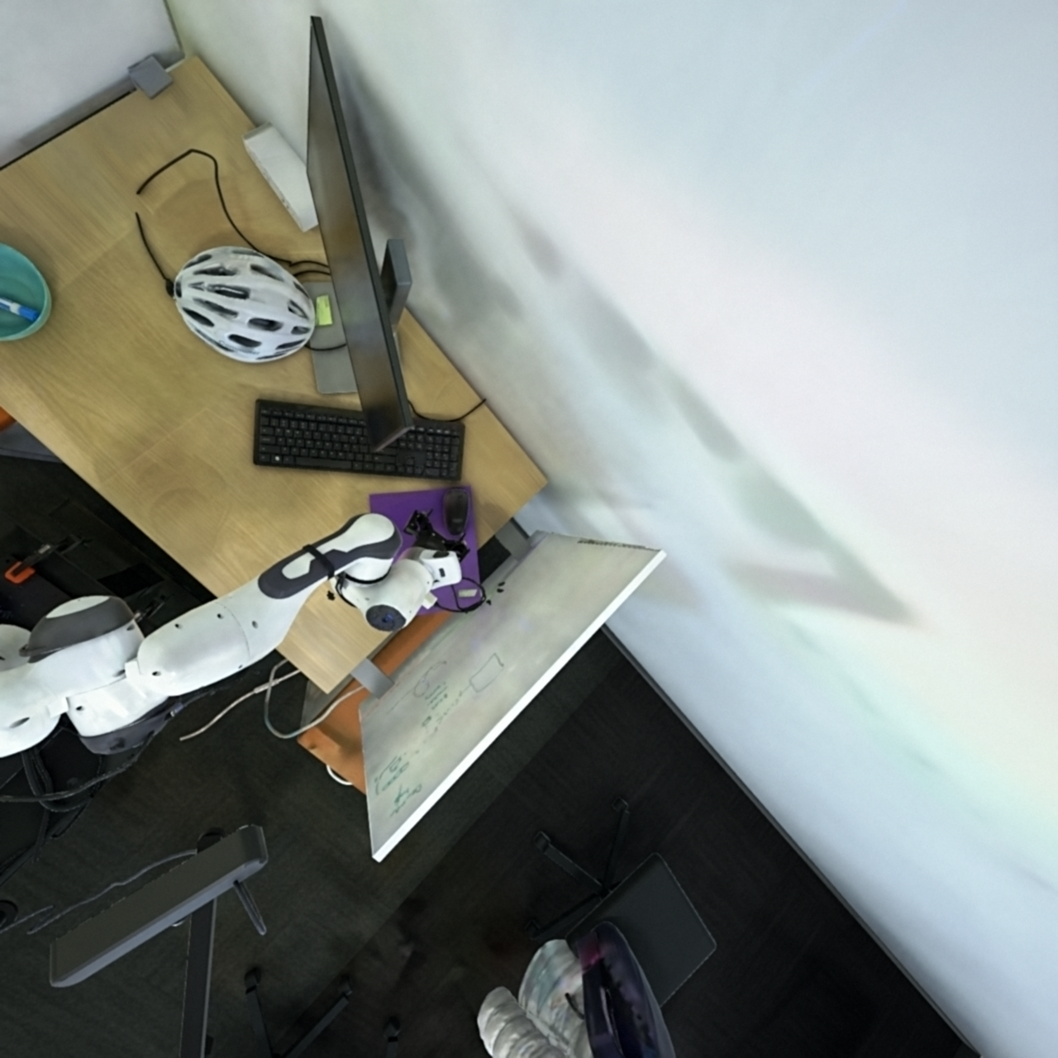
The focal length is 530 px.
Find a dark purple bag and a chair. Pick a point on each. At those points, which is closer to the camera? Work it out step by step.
Dark purple bag: at (608, 971), depth ≈ 165.6 cm
Chair: at (645, 924), depth ≈ 190.9 cm
Depths: 165.6 < 190.9
Answer: dark purple bag
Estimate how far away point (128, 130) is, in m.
1.04
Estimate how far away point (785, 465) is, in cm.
66.8
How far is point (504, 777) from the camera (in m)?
2.17
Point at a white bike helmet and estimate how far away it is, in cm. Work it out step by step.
Pixel: (235, 284)
Opposite edges: (214, 349), (273, 261)
Size in pixels = √((273 − 214)² + (349 − 261)²) = 106 px
Real size ≈ 20.9 cm
Distance from the camera = focal length × real size ÷ size in pixels = 530 × 20.9 ÷ 106 = 104.5 cm
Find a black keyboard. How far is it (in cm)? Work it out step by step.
Pixel: (346, 444)
Opposite edges: (253, 431), (463, 450)
Size in pixels = √((463 − 253)² + (450 − 431)²) = 211 px
Real size ≈ 44.8 cm
Distance from the camera = focal length × real size ÷ size in pixels = 530 × 44.8 ÷ 211 = 112.5 cm
